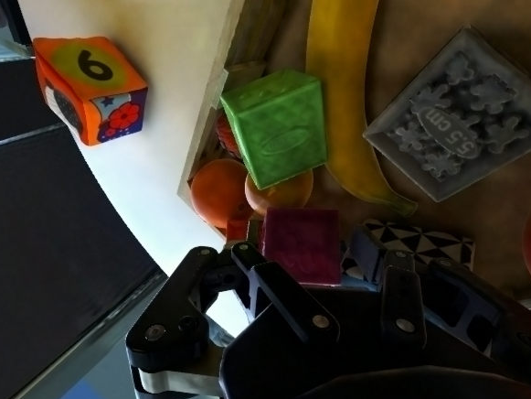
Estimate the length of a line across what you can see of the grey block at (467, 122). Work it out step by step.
Actual span ≈ 5.5 cm
Endpoints: (416, 74), (509, 162)
Apparent span = sqrt((509 - 416)^2 + (162 - 74)^2) = 128 px
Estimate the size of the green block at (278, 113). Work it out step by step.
Actual span ≈ 7.5 cm
Endpoints: (264, 77), (303, 172)
Apparent span = sqrt((303 - 264)^2 + (172 - 77)^2) = 103 px
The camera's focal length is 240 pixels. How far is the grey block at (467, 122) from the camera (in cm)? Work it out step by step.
Depth = focal length * actual span / apparent span = 240 * 5.5 / 128 = 10.3 cm
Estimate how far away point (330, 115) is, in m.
0.151
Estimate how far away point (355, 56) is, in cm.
13.3
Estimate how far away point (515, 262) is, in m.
0.170
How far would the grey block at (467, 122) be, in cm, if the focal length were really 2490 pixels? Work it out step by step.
Depth = focal length * actual span / apparent span = 2490 * 5.5 / 128 = 107.0 cm
